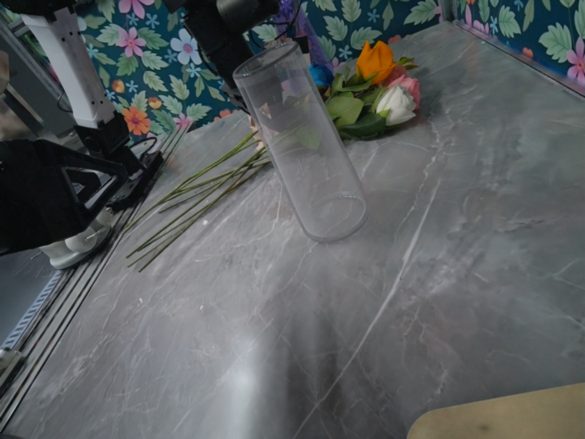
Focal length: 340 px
Which is further off, the clear glass vessel at column 279, row 86 or the white rose at column 388, row 111?
Answer:
The white rose.
Is it the case that the surface at column 120, row 285 lies farther from the camera than the surface at column 127, row 118? True or false?
Answer:
False.
The white rose at column 388, row 111 is how far from the clear glass vessel at column 279, row 86?
Answer:
243 millimeters.
camera to the surface at column 160, row 16 distance pls
Answer:
863 millimeters.
what depth is the surface at column 129, row 343 at
Answer:
402 millimeters.
